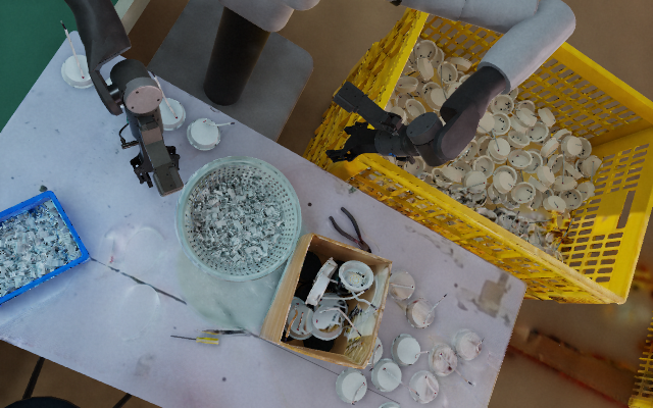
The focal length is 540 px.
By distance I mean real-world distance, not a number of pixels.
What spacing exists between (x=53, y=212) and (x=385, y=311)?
734 mm

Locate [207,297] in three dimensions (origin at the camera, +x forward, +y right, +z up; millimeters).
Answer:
(1133, -250, -196)

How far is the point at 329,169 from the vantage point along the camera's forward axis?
144.8 cm

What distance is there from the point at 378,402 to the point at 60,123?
904 millimetres

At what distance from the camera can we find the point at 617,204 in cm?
158.0

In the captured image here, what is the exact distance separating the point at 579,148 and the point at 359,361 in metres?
1.115

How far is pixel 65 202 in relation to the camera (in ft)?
3.535

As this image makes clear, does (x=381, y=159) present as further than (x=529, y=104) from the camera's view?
No

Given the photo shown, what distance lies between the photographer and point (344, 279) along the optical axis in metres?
1.121

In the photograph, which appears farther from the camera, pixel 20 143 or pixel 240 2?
pixel 240 2

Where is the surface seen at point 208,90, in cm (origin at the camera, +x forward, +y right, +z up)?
(171.9, -37.6, 36.3)

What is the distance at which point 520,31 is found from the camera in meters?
0.955

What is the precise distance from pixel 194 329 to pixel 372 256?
398 millimetres

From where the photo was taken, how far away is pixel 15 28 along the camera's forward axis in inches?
45.21

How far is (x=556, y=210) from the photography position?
1.653 metres

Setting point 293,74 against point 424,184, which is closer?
point 424,184

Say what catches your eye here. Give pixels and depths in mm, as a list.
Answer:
- yellow crate [630, 98]: 1542 mm
- pale green basket [197, 259]: 1053 mm
- white round lamp housing [198, 136]: 1166 mm

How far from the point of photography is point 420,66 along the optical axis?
5.222 ft
